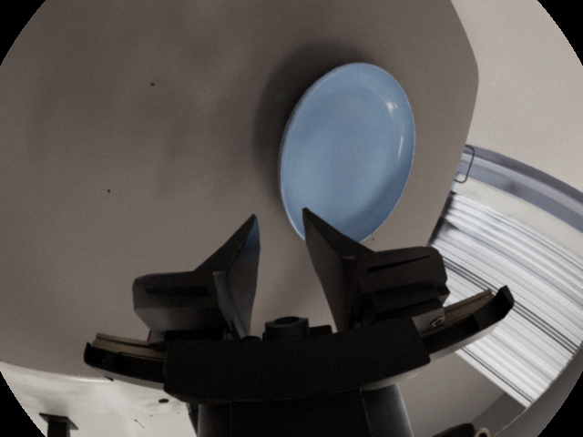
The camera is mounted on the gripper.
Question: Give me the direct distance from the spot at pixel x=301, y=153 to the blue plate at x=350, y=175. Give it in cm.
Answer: Around 7.3 cm, point to point.

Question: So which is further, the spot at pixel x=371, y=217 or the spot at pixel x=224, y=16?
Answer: The spot at pixel x=371, y=217 sits farther back.

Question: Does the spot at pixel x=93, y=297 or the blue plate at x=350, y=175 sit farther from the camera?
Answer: I'd go with the blue plate at x=350, y=175.

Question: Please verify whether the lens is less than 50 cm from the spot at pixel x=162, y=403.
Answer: yep

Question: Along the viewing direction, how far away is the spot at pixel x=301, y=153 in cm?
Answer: Roughly 19.6 cm.

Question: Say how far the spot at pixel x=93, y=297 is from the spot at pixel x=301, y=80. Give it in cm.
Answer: I'd say 26.7 cm.

